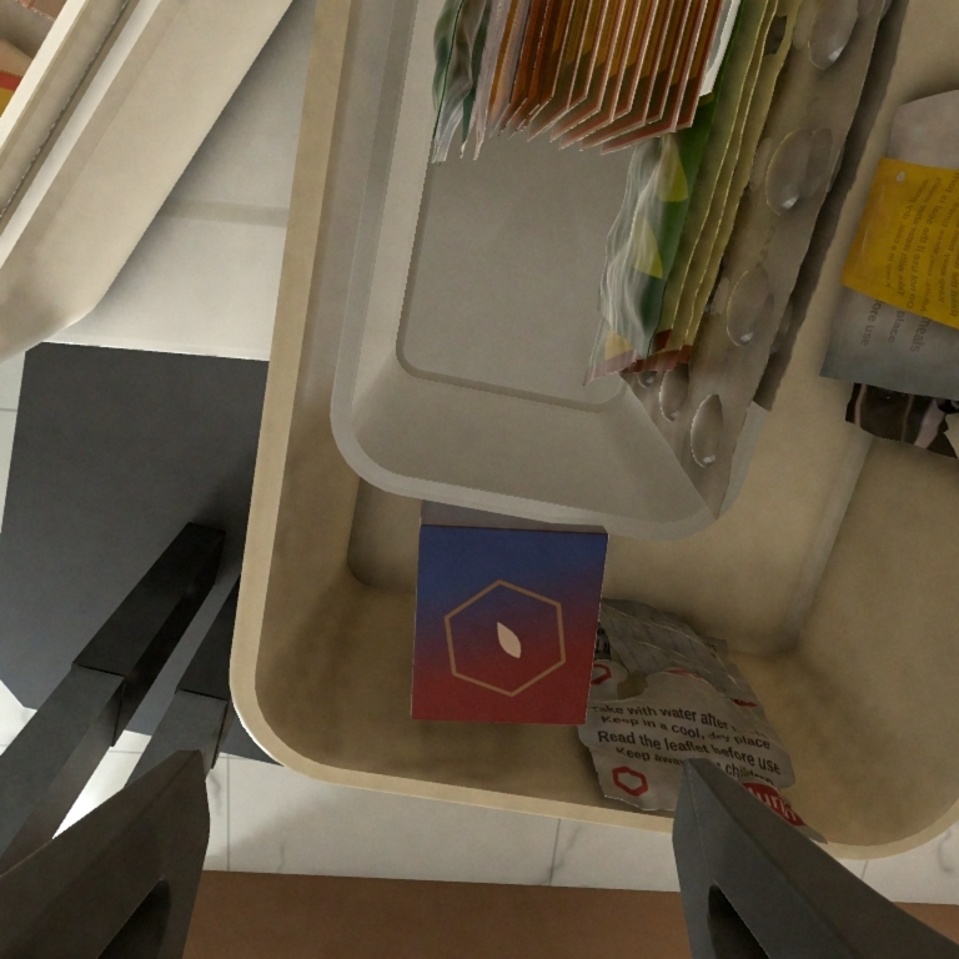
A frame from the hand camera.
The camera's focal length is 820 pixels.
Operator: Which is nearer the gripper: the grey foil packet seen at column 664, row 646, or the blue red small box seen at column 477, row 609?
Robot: The nearer one: the blue red small box.
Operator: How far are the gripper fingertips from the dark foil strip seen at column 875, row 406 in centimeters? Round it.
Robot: 18 cm in a straight line.
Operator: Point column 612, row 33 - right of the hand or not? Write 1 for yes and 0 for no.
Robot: 1
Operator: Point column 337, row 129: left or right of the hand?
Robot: Left.
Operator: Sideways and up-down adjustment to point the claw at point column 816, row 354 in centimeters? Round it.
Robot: Correction is 11 cm to the right and 2 cm up.
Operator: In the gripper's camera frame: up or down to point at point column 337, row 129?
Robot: Camera frame says up.
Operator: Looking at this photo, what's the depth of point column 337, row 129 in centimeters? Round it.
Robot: Roughly 15 cm.
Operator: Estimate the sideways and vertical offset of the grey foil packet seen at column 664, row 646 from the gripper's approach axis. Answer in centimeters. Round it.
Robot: To line the gripper up with the grey foil packet seen at column 664, row 646 in its own frame, it should move 6 cm to the right and 7 cm down.
